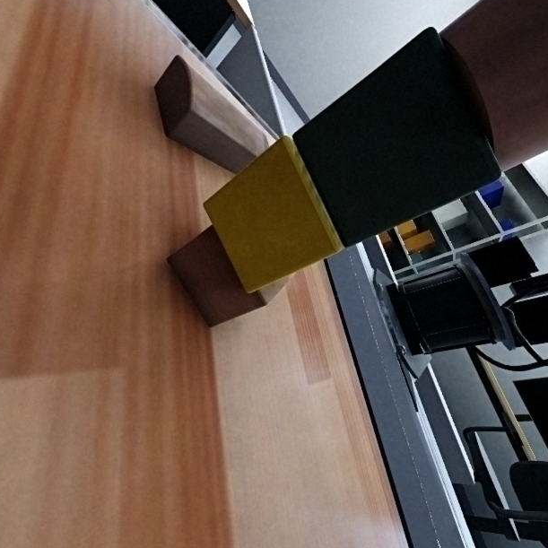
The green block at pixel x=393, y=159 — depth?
Around 0.044 metres
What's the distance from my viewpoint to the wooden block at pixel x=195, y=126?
Around 0.106 metres
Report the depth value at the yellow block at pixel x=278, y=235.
Around 0.056 metres
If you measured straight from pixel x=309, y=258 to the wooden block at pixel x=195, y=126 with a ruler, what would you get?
Around 0.092 metres
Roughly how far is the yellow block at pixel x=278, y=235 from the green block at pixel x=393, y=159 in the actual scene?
Around 0.027 metres
